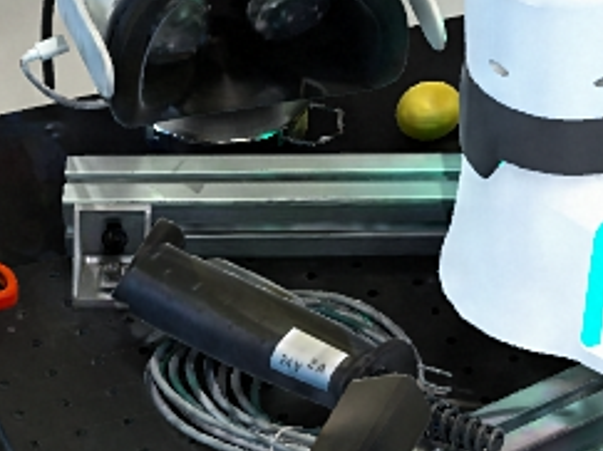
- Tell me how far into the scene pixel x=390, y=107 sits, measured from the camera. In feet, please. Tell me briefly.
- Measured from the camera, pixel x=390, y=107 is 12.5 ft away.
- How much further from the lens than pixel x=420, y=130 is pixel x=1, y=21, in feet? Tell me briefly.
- Along the optical axis, pixel x=1, y=21 is offset behind pixel x=420, y=130 by 4.2 ft.
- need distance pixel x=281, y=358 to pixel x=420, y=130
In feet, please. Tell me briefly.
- Pixel x=281, y=358 and pixel x=420, y=130 sit about 0.8 ft from each other.
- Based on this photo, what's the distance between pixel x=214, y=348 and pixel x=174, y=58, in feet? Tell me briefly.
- Going straight from pixel x=214, y=348 to pixel x=174, y=58 covers 0.7 ft.
